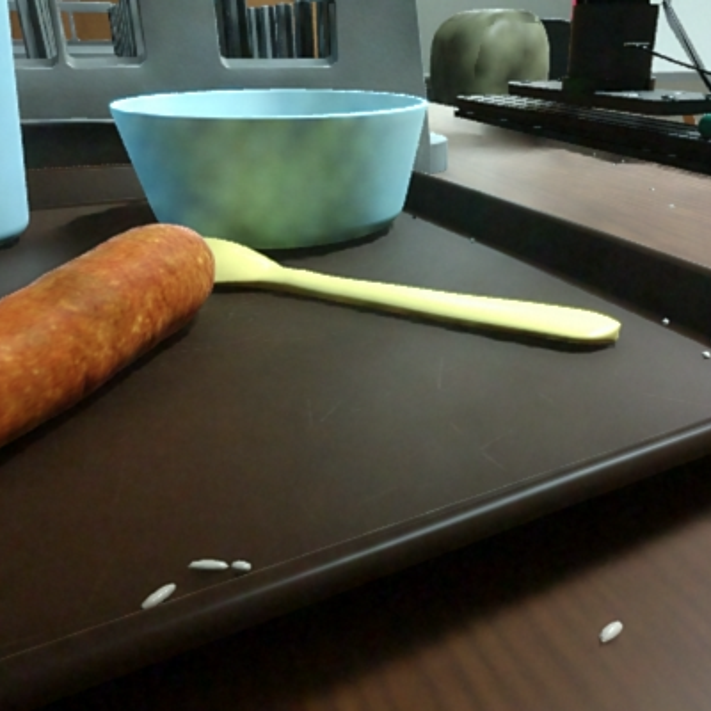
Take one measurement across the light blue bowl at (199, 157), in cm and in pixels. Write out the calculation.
True size: about 9.9 cm
Opposite edges: (135, 169), (412, 169)
Size in the image = 412 - 135 = 277 px
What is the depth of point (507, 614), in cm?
10.2
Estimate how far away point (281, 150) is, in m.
0.224
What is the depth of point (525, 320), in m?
0.182
